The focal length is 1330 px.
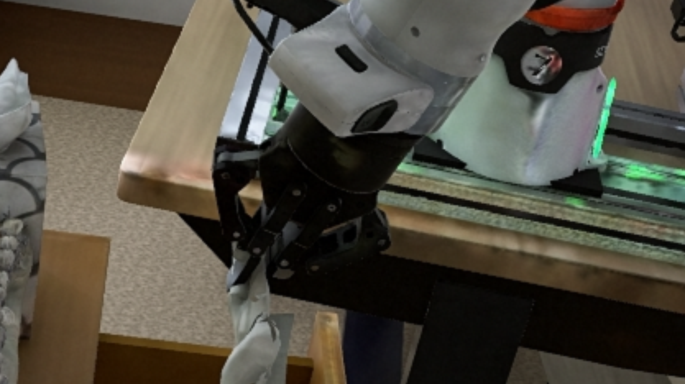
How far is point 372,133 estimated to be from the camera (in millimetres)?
776

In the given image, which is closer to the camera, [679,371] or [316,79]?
[316,79]

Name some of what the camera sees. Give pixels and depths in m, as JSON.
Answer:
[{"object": "white napkin", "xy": [266, 376], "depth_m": 0.822}]

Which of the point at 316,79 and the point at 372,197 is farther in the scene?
the point at 372,197

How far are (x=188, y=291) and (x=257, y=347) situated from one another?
5.110ft

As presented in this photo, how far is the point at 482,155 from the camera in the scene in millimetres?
1170

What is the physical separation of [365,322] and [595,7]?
3.653 ft

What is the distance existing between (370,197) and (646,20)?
97.7 cm

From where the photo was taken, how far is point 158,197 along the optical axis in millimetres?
1140

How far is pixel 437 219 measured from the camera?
116.9 centimetres

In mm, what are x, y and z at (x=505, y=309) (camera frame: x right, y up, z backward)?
(144, -105, -1193)

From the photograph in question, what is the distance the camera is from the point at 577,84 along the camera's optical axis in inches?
45.38

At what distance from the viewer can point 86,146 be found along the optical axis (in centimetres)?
274.0

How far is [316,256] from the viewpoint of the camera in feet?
2.847

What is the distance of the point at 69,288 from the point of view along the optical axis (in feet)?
3.205

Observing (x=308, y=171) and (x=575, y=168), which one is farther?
(x=575, y=168)

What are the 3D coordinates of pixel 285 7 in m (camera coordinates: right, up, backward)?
(-0.036, 0.115, -0.831)

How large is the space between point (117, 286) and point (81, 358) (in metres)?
1.438
